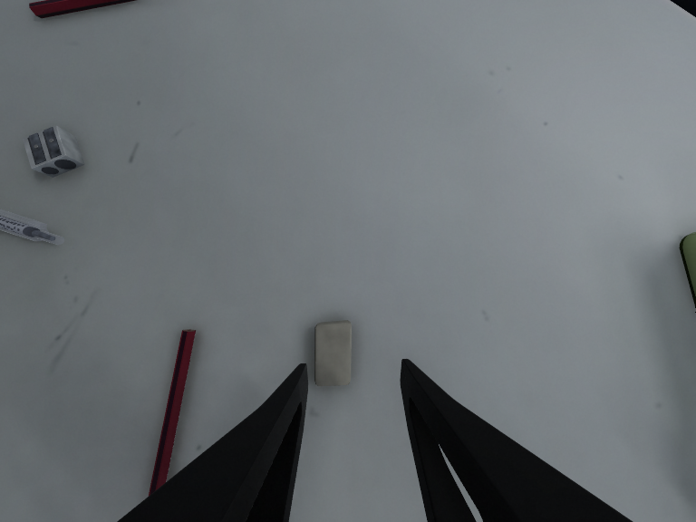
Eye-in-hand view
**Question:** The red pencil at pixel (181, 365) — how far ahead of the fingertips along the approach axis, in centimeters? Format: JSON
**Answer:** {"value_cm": 3.4}

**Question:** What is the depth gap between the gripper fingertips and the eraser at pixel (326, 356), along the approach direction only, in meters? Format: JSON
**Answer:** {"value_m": 0.033}

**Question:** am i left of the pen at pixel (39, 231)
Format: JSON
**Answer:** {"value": false}

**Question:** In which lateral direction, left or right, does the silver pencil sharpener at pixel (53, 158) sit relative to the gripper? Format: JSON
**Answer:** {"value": "left"}

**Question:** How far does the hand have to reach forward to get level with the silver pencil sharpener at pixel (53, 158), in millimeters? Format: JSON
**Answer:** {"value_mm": 94}

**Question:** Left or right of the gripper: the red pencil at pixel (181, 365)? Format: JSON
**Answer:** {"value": "left"}

